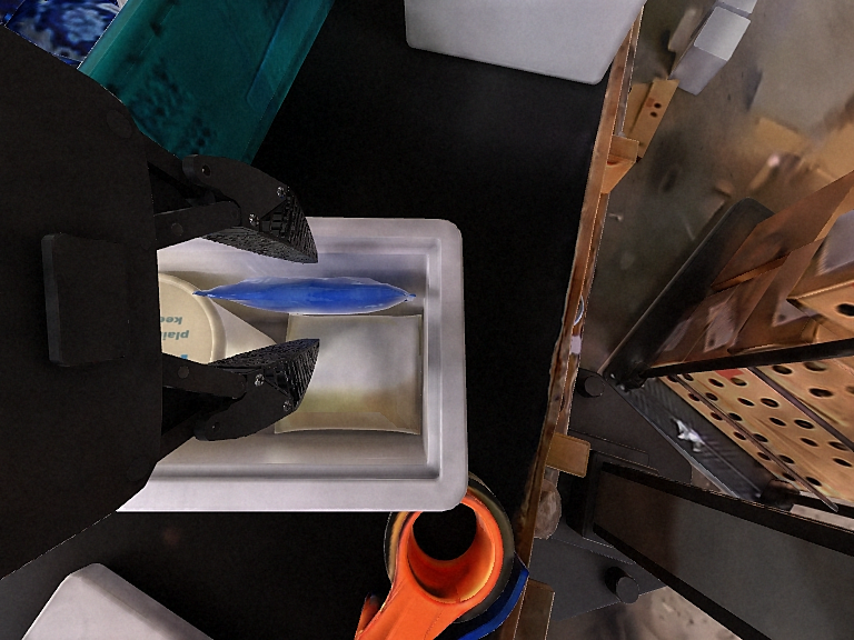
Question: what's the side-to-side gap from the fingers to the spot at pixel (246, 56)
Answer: That's 14.9 cm to the left.

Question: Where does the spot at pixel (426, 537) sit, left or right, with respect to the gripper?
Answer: Right, I think.

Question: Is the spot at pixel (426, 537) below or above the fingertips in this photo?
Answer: In the photo, the spot at pixel (426, 537) is below the fingertips.

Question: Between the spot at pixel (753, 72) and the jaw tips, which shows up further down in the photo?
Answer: In the photo, the jaw tips appear further down.

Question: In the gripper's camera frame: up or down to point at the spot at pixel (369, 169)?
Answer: Should be up.

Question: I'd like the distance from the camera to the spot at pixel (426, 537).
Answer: Approximately 31.2 cm.

